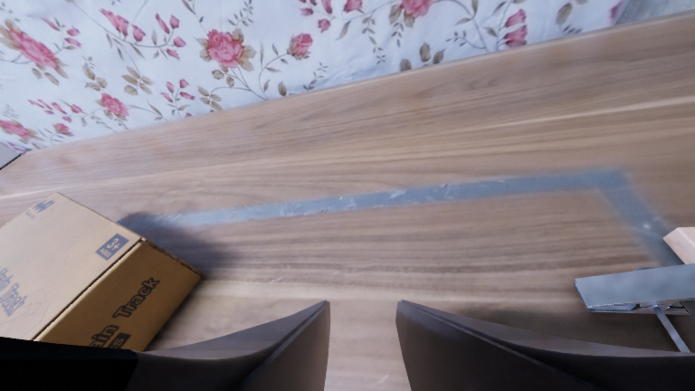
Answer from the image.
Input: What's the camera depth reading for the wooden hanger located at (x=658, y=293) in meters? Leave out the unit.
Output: 0.117
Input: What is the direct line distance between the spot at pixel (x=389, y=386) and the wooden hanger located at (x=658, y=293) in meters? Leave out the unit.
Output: 0.141
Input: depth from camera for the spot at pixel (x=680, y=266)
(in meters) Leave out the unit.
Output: 0.118
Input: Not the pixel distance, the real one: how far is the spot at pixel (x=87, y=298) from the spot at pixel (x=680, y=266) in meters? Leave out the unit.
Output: 0.329
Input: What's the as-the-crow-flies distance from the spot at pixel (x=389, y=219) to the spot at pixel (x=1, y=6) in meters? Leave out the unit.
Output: 0.662
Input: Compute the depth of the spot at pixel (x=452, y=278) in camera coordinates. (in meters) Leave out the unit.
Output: 0.166
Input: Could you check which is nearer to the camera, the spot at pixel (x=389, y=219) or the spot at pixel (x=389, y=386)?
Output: spot at pixel (x=389, y=386)
